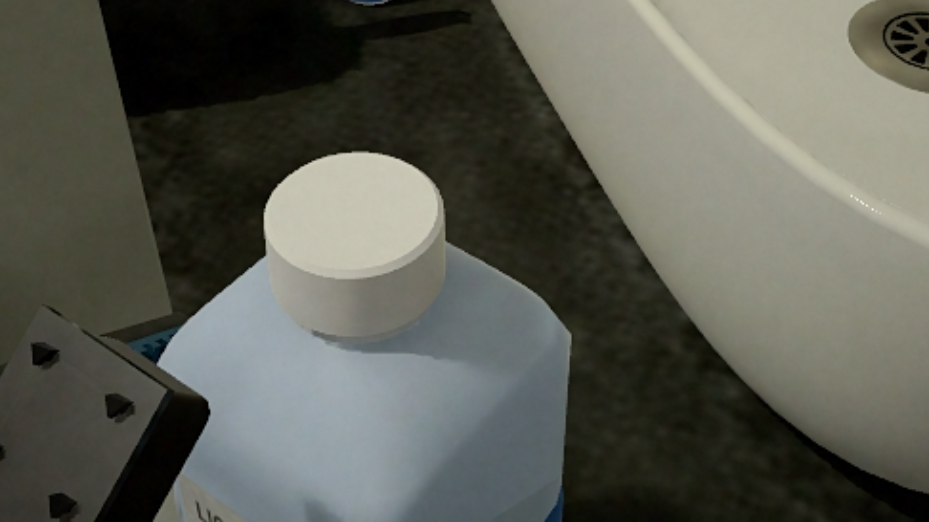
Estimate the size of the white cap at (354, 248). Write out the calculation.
Physical span: about 3.6 cm
Edge pixels: (354, 153), (354, 336)
Span in the image = 336 - 153 = 183 px
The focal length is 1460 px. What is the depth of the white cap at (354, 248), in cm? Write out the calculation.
Distance = focal length * physical span / span in the image = 1460 * 3.6 / 183 = 28.7 cm
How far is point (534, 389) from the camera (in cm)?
28.9
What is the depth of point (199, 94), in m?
0.55
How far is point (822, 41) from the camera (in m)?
0.56
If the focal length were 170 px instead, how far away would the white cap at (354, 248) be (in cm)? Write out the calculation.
Distance = focal length * physical span / span in the image = 170 * 3.6 / 183 = 3.3 cm
